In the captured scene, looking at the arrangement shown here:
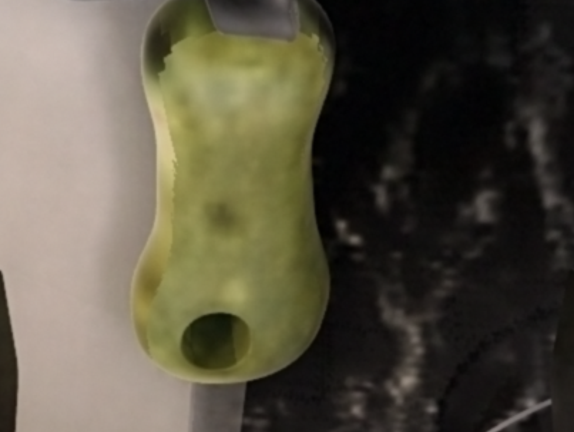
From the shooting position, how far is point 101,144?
130 mm

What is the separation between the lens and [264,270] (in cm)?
11.6

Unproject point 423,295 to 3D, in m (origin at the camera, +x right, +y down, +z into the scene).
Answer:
(0.018, 0.011, 0.139)

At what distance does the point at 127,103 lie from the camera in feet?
0.414

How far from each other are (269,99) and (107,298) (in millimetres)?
58

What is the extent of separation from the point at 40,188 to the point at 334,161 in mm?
39

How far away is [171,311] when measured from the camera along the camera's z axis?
0.119 meters

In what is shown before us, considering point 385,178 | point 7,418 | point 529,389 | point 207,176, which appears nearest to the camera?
point 7,418

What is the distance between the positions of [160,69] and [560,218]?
0.058 meters

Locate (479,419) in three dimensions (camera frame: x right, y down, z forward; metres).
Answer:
(0.029, 0.030, 0.154)

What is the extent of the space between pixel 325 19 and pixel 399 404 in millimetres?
70

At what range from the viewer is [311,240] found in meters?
0.118

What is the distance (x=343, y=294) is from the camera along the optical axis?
139 mm

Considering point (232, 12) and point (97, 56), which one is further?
point (97, 56)

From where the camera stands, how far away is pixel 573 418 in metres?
0.083

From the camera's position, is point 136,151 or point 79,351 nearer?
point 136,151

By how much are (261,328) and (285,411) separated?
1.43 inches

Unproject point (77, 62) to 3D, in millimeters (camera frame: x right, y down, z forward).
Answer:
(-25, -18, 123)

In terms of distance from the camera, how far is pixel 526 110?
0.395ft

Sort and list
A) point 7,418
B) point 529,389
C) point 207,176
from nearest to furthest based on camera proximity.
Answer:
point 7,418
point 207,176
point 529,389

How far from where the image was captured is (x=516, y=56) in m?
0.116

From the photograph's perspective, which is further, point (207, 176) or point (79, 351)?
point (79, 351)
